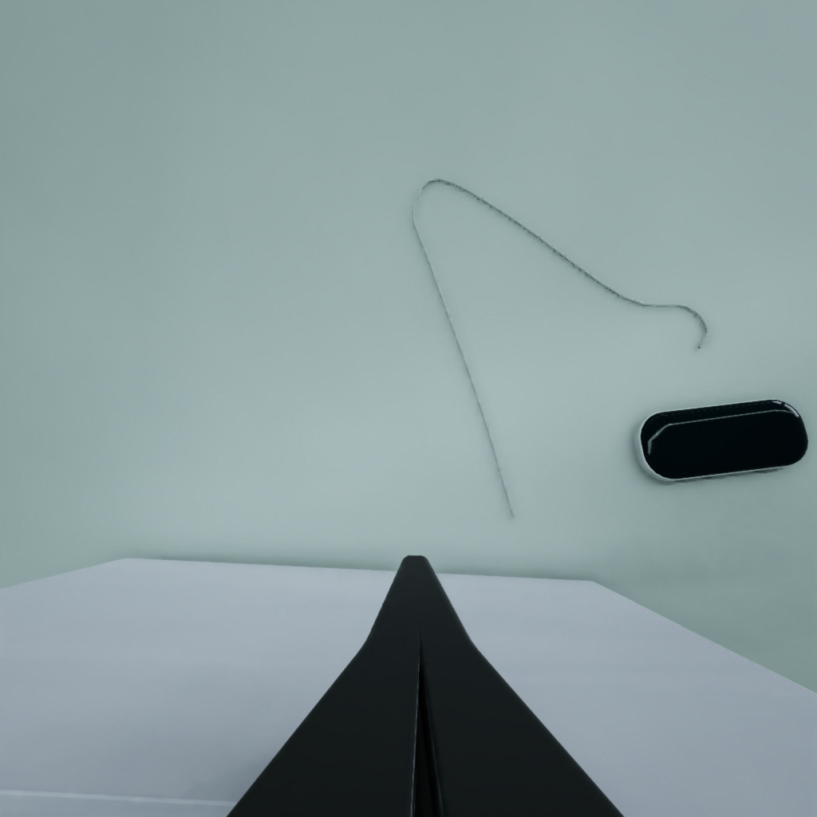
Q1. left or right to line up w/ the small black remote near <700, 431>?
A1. right

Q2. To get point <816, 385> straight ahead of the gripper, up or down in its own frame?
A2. In the gripper's own frame, the vertical direction toward point <816, 385> is down.

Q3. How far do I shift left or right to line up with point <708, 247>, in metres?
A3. My estimate is 0.24 metres right.

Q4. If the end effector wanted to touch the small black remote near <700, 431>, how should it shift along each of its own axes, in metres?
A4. Move the gripper 0.20 metres right, 0.09 metres down and 0.22 metres forward.

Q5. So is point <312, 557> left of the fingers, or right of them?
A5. Left for point <312, 557>.

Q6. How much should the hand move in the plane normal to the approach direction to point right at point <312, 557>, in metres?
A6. The alignment correction needed for point <312, 557> in the gripper frame is 0.07 metres left and 0.16 metres down.

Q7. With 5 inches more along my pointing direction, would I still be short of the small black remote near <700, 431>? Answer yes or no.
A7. yes

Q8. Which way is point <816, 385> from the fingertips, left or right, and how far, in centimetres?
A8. 30 centimetres right to line up with point <816, 385>.

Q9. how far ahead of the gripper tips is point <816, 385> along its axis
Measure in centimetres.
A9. About 26 centimetres along the axis.

